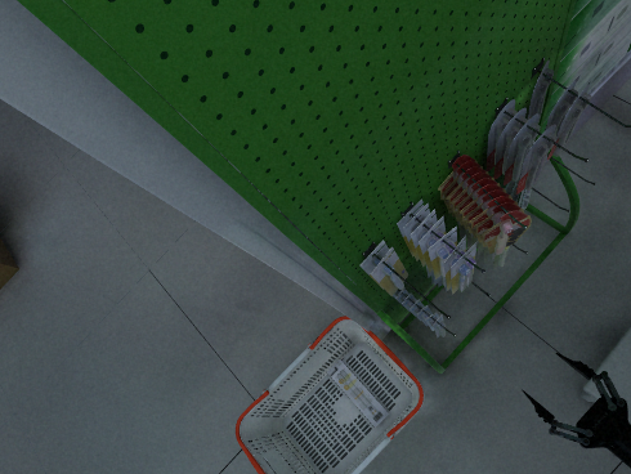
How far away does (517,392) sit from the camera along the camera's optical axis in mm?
1365

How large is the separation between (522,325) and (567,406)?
10.06 inches

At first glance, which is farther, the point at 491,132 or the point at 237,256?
the point at 237,256

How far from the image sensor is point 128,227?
2.037m

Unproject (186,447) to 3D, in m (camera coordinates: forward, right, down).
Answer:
(1.637, -0.459, 0.749)

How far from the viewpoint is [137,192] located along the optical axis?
2.083 metres

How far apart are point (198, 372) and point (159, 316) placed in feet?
0.979

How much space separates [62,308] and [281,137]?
1.924 m

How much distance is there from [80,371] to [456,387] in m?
1.465

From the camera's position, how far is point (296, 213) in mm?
566

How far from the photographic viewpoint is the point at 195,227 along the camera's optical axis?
1.925 meters

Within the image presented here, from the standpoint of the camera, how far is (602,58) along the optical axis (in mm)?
1205

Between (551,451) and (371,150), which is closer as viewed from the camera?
(371,150)

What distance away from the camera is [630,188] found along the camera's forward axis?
1.444 metres

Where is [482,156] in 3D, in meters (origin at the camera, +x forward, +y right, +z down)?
(0.937, 0.341, -0.164)

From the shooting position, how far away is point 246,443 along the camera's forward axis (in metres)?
1.347

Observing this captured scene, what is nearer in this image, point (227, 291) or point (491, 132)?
point (491, 132)
